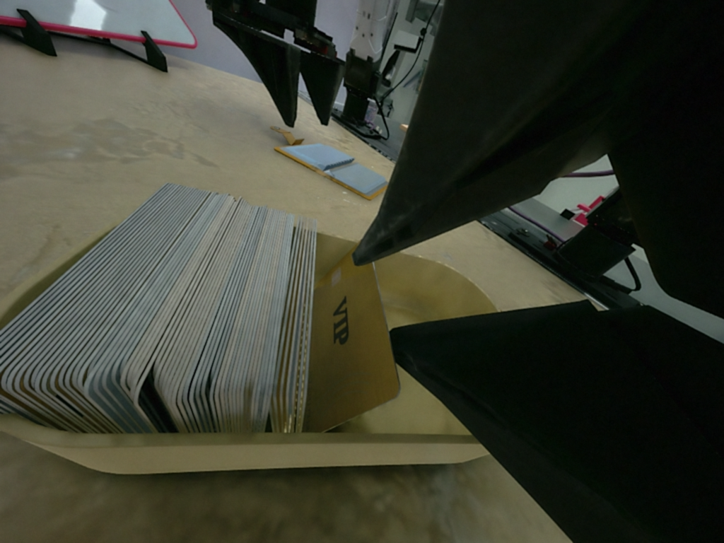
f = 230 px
The picture puts the credit card @ (307, 362) at a depth of 6.2 cm.
Between the point at (404, 404) and the card holder @ (360, 185), the lens is nearest to the point at (404, 404).
The camera is separated from the point at (170, 522) by 7.1 cm.
The camera is separated from the point at (49, 204) by 13.8 cm.
